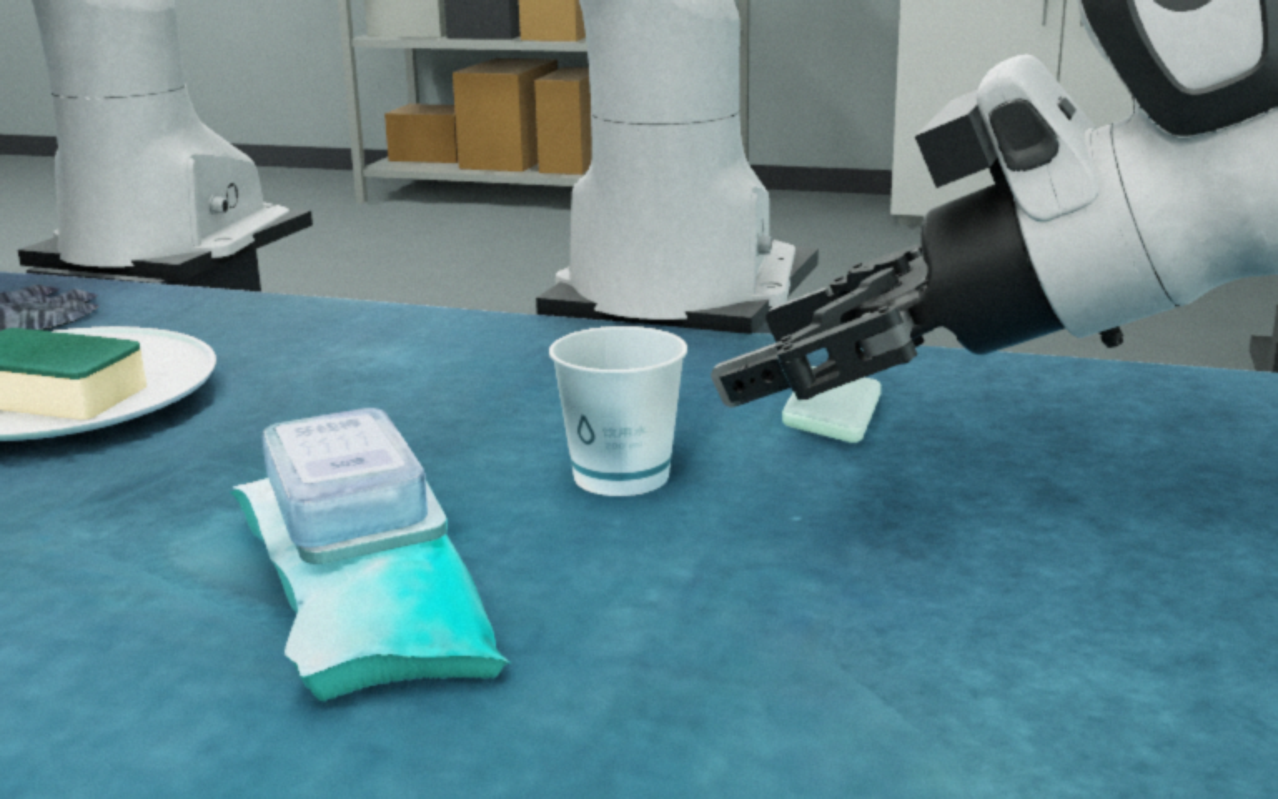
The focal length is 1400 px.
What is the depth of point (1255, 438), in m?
0.817
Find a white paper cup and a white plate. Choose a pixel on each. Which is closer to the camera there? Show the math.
White paper cup: pixel (641, 373), depth ≈ 72.7 cm
White plate: pixel (172, 377), depth ≈ 93.0 cm
Compare the depths: 72.7 < 93.0
Closer to the camera: white paper cup
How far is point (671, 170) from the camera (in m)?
1.004
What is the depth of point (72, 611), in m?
0.652
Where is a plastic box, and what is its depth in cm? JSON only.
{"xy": [302, 533], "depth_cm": 60.1}
